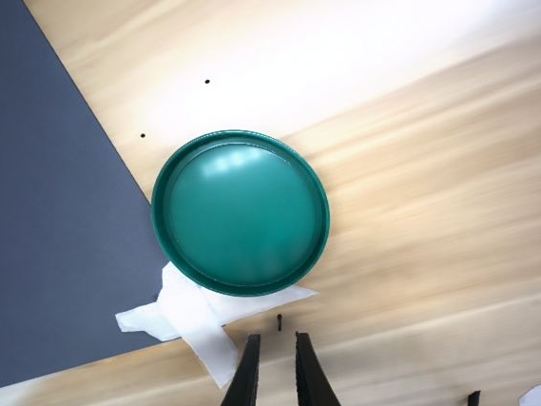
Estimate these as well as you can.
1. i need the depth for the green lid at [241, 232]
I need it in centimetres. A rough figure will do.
around 10 centimetres
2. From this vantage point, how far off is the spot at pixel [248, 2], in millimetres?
around 74 millimetres
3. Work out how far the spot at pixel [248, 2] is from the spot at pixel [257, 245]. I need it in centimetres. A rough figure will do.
around 10 centimetres
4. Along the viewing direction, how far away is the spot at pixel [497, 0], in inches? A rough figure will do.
around 3 inches
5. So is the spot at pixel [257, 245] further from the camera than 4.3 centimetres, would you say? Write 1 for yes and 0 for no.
1
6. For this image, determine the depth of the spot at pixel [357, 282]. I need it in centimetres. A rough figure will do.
around 11 centimetres
